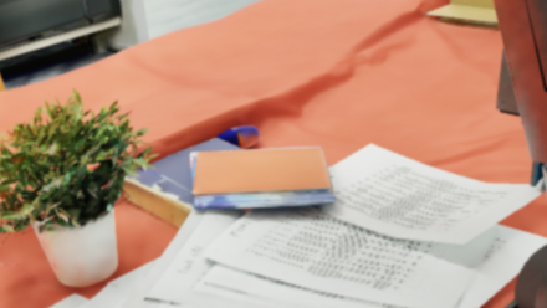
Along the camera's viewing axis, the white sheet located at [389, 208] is 121.4 cm out.
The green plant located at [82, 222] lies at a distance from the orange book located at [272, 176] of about 30.2 cm.
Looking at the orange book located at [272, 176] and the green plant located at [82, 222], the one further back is the orange book.
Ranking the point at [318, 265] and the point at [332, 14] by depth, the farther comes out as the point at [332, 14].
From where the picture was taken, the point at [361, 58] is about 176.5 cm away.
